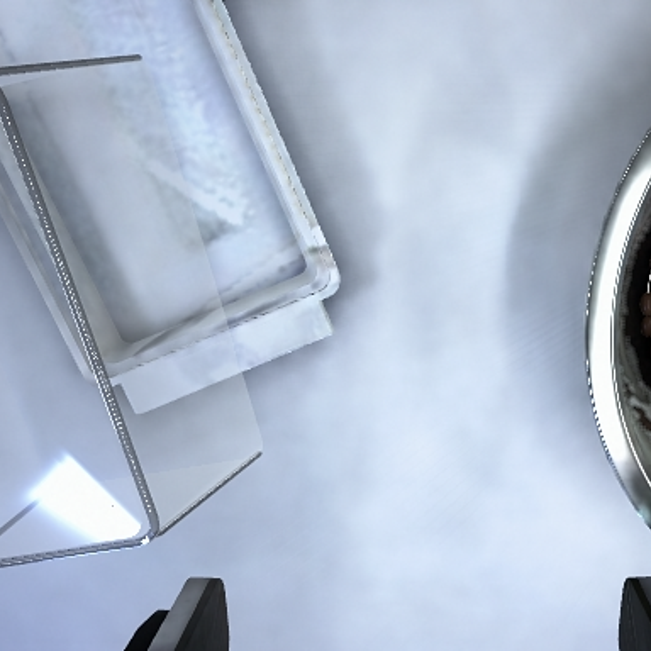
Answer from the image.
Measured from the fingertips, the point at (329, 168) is 15.5 centimeters away.
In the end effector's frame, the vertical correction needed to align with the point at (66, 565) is 6.6 centimeters down.
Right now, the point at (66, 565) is 18.3 centimeters from the gripper tips.
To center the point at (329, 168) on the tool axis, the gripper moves 3.6 centimeters left and 8.9 centimeters up.
